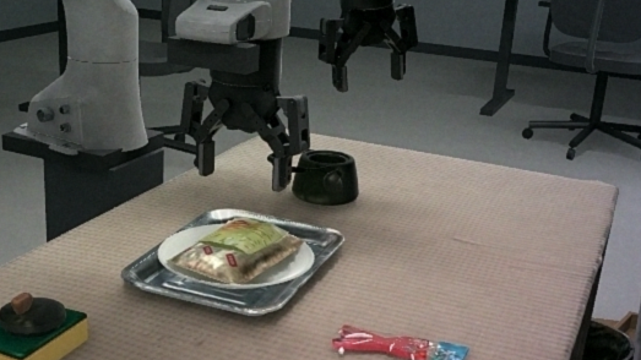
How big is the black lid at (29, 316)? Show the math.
Real span ≈ 6.1 cm
Opposite edges: (0, 309), (61, 324)
Apparent span = √((61 - 0)² + (324 - 309)²) = 63 px
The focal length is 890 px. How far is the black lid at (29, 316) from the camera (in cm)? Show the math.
Distance = focal length · real span / apparent span = 890 · 6.1 / 63 = 86.2 cm
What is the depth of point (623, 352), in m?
1.964
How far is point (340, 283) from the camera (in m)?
1.027
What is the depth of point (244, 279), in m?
0.973
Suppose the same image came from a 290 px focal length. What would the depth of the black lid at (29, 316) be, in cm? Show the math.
Distance = focal length · real span / apparent span = 290 · 6.1 / 63 = 28.1 cm
